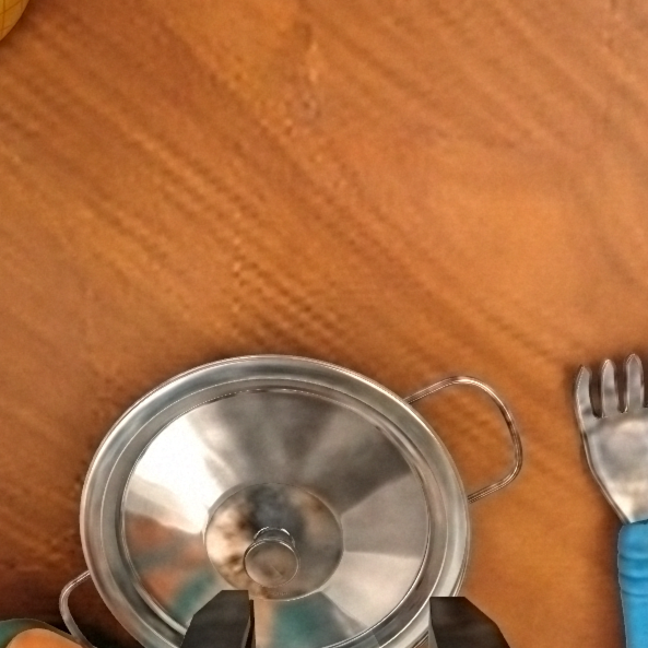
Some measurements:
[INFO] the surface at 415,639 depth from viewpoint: 0.17 metres.
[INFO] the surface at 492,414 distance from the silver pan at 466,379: 0.04 metres.
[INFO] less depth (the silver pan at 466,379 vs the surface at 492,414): The silver pan at 466,379.
